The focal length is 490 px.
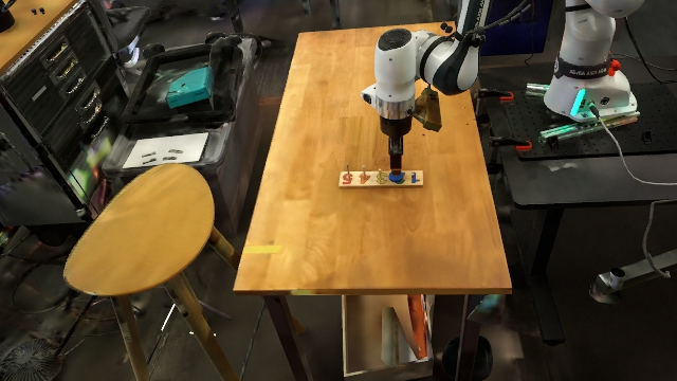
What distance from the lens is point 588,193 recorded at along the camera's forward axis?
3.837ft

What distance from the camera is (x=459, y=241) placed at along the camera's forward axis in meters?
1.113

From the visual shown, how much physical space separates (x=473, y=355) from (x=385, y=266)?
42.8 centimetres

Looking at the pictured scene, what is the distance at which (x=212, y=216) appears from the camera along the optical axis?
1.214 m

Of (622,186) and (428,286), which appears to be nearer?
(428,286)

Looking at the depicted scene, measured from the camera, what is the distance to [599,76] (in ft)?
3.979

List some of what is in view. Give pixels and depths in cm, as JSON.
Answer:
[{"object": "wooden board", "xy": [362, 182], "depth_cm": 126.9}, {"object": "wooden stool", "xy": [148, 211], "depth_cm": 126.3}]

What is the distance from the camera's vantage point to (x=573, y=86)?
48.78 inches

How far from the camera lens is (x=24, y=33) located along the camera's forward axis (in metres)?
1.854

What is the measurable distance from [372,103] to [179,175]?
1.838 feet

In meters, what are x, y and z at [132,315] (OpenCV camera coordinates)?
(-0.538, 0.328, 1.283)

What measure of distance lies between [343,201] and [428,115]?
316mm

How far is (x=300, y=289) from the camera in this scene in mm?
1070

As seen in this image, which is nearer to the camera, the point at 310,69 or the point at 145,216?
the point at 145,216

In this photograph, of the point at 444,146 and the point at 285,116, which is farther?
the point at 285,116

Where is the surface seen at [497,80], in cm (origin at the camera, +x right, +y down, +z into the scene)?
(50.0, -34.4, 154.2)

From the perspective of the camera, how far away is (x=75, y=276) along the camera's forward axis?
112.1 centimetres

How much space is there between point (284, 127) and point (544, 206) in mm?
770
